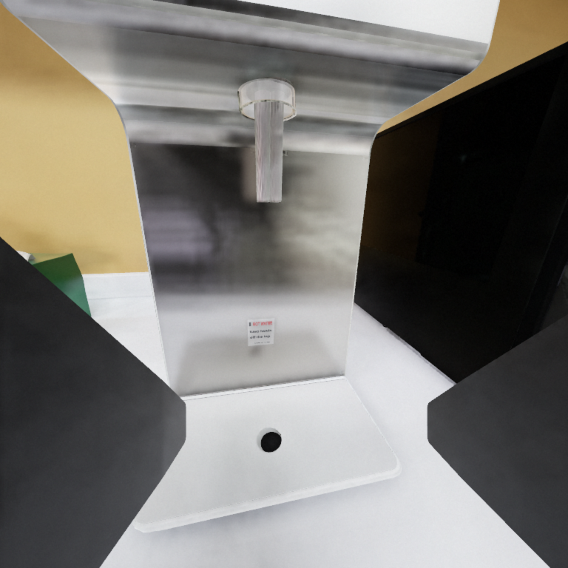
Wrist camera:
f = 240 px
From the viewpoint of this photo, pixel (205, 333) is 21.2 centimetres away.
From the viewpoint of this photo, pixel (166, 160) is 16.6 centimetres away.
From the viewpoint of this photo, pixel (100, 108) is 44.1 centimetres away.
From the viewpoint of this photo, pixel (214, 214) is 18.3 centimetres away.
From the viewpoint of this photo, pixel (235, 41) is 9.0 centimetres away.
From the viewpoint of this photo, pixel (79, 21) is 8.0 centimetres away.
